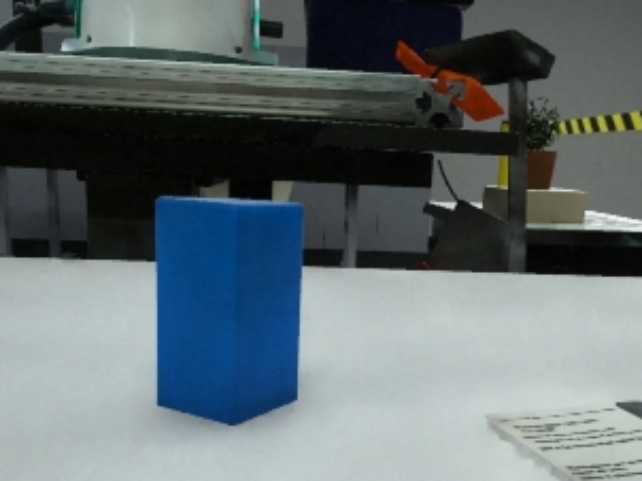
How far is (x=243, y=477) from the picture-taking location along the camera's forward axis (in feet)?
0.58

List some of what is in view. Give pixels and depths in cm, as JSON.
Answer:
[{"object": "blue block", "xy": [211, 309], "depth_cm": 21.1}, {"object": "printed card", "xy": [626, 428], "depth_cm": 20.8}]

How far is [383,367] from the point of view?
0.900 ft

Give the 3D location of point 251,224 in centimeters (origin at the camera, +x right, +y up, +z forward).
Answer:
(-1.8, 0.4, 20.9)

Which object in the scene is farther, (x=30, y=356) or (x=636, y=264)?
(x=636, y=264)

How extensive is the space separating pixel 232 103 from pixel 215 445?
18.65 inches

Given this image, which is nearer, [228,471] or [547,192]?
[228,471]

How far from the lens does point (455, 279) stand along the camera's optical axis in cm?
47.6

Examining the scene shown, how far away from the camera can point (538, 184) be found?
922 millimetres

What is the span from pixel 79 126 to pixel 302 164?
18.7 cm

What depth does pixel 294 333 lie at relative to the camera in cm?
22.8

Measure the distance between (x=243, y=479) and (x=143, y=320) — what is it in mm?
175

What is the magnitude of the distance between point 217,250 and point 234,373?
0.03 metres

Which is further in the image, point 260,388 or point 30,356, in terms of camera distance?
point 30,356

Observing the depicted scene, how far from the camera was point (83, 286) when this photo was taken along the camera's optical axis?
0.42 metres

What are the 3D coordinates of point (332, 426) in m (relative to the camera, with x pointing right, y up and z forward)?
(0.003, -0.053, 0.213)

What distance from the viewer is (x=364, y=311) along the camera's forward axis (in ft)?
1.22

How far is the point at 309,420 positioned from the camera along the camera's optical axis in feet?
0.71
